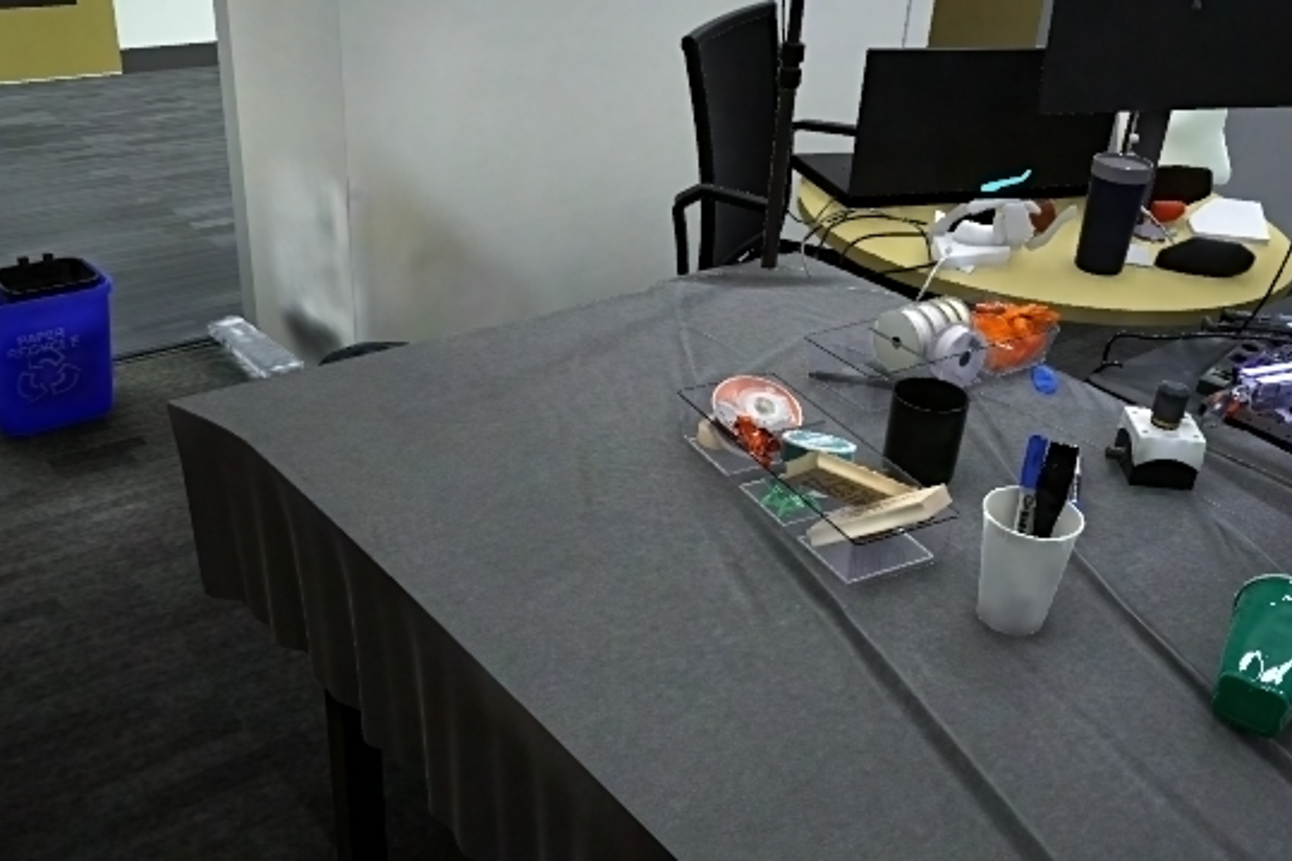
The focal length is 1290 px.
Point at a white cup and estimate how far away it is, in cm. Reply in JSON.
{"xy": [1025, 570], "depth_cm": 112.0}
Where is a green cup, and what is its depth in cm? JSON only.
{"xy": [1269, 642], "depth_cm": 107.1}
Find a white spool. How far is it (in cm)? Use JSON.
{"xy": [912, 331], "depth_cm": 157.4}
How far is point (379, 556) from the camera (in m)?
1.19
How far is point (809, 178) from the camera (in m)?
2.37
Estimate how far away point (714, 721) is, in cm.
102.9
